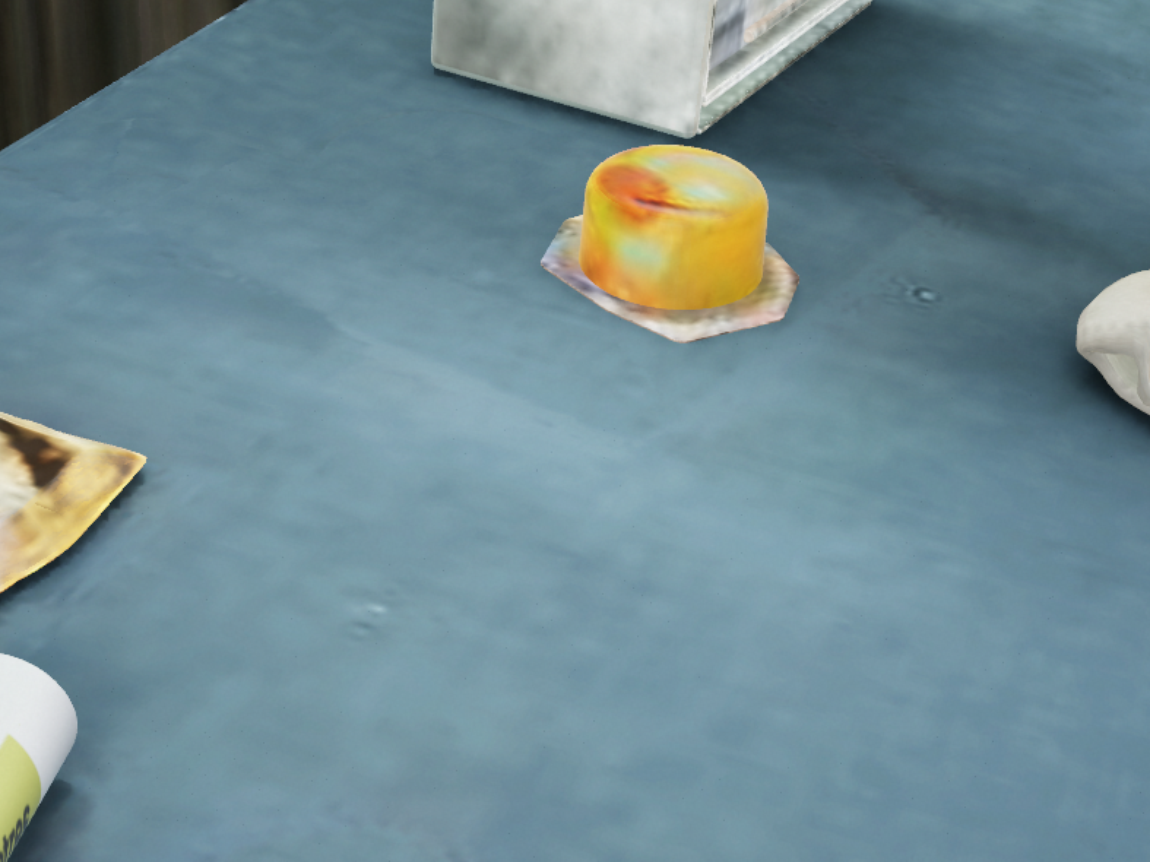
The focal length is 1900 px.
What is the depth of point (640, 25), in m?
0.776
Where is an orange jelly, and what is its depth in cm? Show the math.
Pixel: (712, 257)
Endpoints: (586, 187), (789, 303)
Apparent size = √((789 − 586)² + (303 − 187)²) = 234 px
Real size ≈ 8.4 cm
Depth = focal length × real size / apparent size = 1900 × 8.4 / 234 = 68.2 cm
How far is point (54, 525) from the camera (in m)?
0.521
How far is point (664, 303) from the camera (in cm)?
66.6
